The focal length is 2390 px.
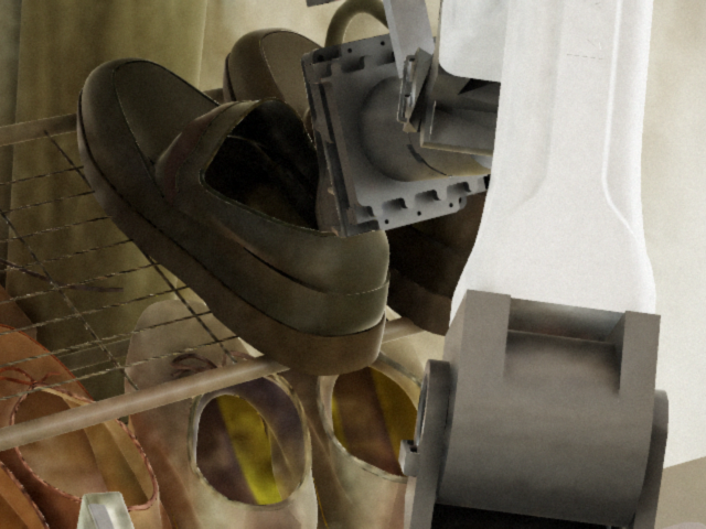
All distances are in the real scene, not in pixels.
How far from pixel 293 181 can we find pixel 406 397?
0.768 ft

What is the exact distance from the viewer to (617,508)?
0.80m

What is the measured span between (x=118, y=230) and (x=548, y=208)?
1.10 m

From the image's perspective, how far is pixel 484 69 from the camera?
1066 millimetres

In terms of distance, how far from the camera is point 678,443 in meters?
1.47

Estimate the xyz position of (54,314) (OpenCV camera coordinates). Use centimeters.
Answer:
(-24.1, 4.1, 193.3)

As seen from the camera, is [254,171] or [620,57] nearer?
[620,57]

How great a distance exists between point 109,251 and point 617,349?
1.12 metres

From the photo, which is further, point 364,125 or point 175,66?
point 175,66

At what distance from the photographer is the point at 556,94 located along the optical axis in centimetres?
82.2

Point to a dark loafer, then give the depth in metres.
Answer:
(210, 170), 1.526 metres

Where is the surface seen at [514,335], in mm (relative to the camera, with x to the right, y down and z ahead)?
(55, 24, 807)

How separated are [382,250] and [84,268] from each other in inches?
22.63

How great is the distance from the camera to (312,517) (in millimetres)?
1493

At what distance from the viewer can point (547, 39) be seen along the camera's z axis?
0.83 meters

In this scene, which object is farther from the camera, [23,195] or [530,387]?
[23,195]

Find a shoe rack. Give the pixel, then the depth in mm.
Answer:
[66,123], 1594 mm

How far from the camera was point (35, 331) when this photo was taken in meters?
1.93

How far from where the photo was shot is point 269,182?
1.52 metres
